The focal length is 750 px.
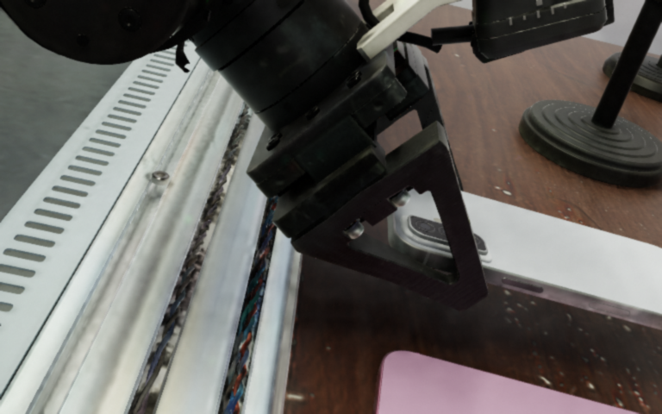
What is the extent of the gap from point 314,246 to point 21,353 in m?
0.111

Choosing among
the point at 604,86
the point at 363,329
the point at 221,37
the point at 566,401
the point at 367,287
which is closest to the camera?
the point at 221,37

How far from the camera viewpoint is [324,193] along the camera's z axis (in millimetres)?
262

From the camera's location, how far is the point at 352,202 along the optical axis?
262mm

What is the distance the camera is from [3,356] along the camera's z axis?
10.31 inches

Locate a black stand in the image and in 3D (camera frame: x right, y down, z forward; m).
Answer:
(584, 134), at (0.184, -0.052, 0.540)

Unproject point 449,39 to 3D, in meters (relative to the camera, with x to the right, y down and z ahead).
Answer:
(0.046, -0.065, 0.290)

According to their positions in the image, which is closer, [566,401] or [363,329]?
[566,401]

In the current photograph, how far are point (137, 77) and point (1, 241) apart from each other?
206 millimetres

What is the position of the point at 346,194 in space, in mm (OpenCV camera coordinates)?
(5, -4, 261)

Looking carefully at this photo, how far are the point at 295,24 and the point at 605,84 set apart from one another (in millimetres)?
554

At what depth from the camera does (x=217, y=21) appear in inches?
10.63

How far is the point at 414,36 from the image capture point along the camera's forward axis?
293mm

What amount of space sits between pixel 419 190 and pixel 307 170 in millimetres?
40

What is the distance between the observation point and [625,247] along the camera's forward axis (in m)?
0.354

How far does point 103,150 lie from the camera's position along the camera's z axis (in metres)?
0.402

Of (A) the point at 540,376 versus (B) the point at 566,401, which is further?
(A) the point at 540,376

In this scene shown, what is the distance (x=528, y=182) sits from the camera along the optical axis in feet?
1.632
